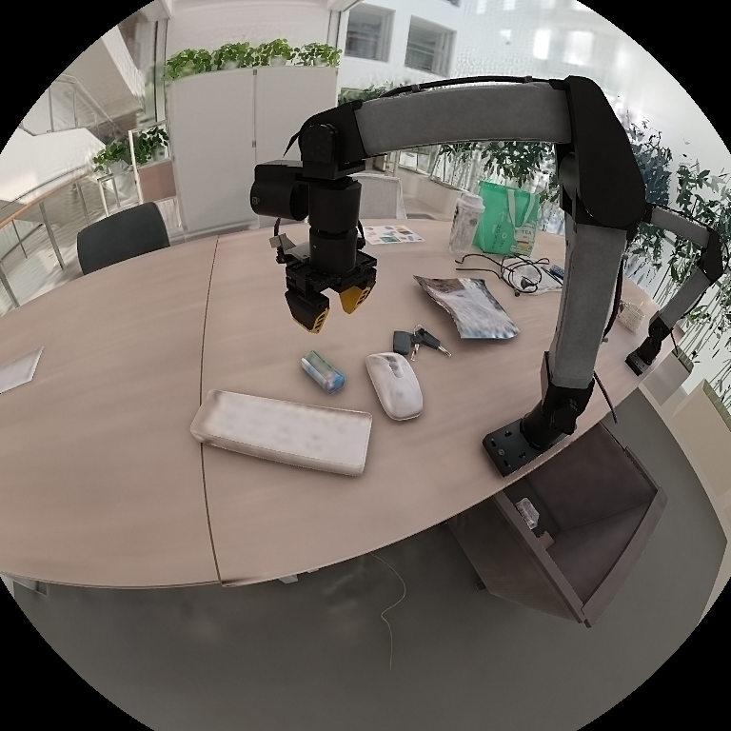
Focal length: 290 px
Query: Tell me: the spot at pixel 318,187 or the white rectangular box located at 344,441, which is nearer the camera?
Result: spot at pixel 318,187
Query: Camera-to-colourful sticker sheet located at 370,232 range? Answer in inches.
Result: 35.8
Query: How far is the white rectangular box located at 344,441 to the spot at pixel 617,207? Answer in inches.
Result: 15.2
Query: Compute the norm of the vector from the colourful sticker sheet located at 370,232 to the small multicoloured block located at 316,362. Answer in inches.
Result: 25.0
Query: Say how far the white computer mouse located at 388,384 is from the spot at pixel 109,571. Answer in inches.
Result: 19.7
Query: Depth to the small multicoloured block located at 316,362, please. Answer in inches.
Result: 18.2
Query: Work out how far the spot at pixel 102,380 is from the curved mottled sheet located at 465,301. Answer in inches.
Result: 31.2
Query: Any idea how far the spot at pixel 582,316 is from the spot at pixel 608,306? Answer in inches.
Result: 1.3
